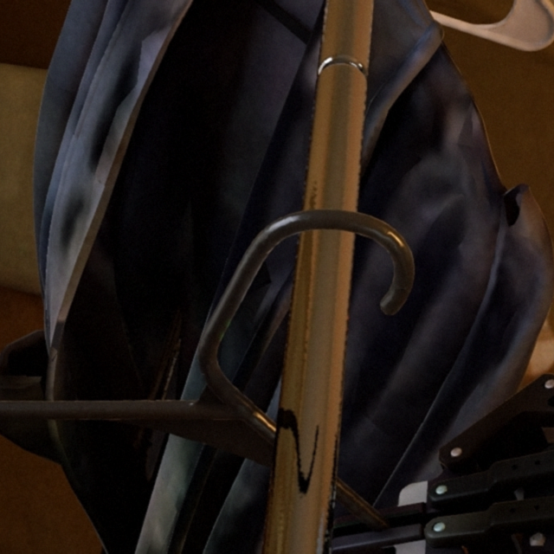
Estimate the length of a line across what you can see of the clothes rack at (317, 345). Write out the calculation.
Actual size ≈ 2.2 cm
Opposite edges: (280, 390), (342, 395)
Size in the image = sqrt((342 - 280)^2 + (395 - 390)^2) = 62 px
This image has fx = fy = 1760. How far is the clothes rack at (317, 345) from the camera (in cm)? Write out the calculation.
Depth = focal length * actual size / size in the image = 1760 * 2.2 / 62 = 62.5 cm
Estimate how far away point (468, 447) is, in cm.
68.6
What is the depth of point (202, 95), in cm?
122.0
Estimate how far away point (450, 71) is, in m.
0.984
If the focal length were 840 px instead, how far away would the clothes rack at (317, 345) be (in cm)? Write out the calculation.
Depth = focal length * actual size / size in the image = 840 * 2.2 / 62 = 29.8 cm
